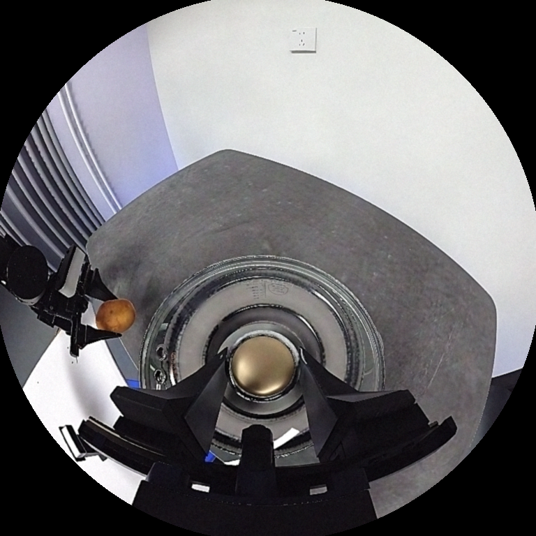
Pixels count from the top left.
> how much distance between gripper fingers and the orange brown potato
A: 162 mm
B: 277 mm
B: 277 mm
